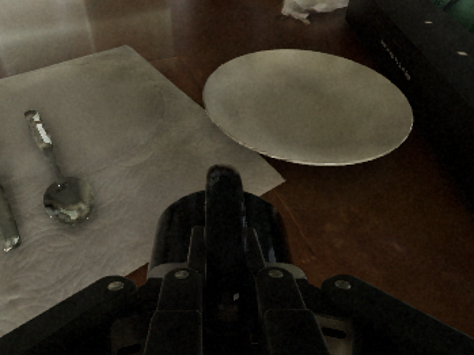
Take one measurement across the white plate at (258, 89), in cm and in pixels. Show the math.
Actual size: about 21.6 cm
Opposite edges: (203, 90), (412, 125)
Apparent size = sqrt((412 - 203)^2 + (125 - 90)^2) = 212 px
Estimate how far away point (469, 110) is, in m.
0.310
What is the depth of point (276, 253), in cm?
17.4
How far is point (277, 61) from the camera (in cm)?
46.6
